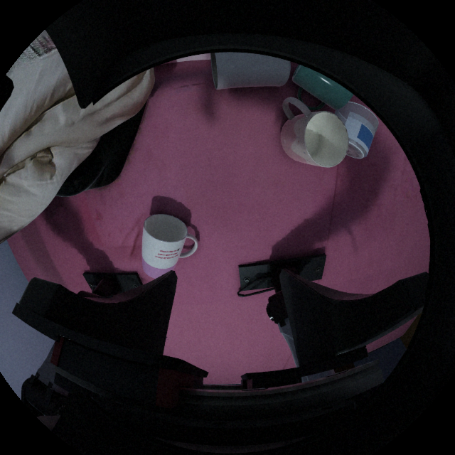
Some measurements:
How far is pixel <303, 142> in front of your fingers, counting only the gripper's forward direction?
[A] 13 inches
[B] 3 inches
[C] 6 inches
Answer:
[C] 6 inches
would 6 inches of forward travel leave the gripper short of the white mug @ <322, 138>
[A] Yes
[B] No
Answer:
[A] Yes
Please find the distance between pixel <205, 107> and the gripper's fingertips.
[A] 7 inches
[B] 11 inches
[C] 4 inches
[D] 5 inches
Answer:
[B] 11 inches
Give the along-axis distance from the fingertip plane to pixel <333, 190>.
[A] 9 inches
[B] 18 inches
[C] 5 inches
Answer:
[A] 9 inches
